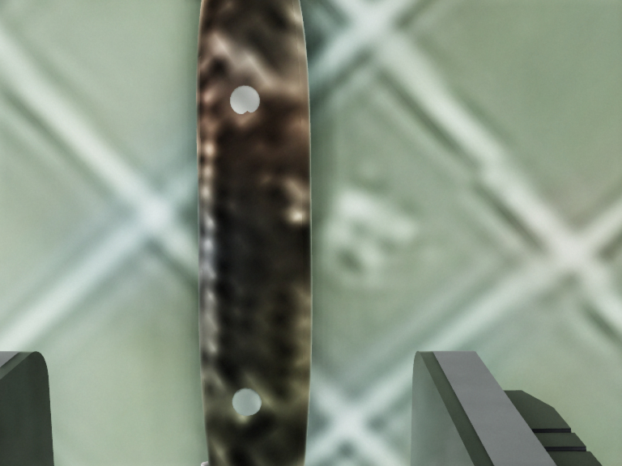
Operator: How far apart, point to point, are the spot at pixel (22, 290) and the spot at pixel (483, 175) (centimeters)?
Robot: 8.0
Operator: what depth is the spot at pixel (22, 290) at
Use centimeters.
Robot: 12.8
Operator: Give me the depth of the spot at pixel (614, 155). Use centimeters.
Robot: 12.3
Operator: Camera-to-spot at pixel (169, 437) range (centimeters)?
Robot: 13.2
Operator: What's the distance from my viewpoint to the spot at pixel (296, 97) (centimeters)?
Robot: 11.1
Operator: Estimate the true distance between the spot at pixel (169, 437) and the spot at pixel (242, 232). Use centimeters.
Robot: 4.5
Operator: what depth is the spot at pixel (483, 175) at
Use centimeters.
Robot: 12.4
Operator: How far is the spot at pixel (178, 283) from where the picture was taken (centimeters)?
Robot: 12.8
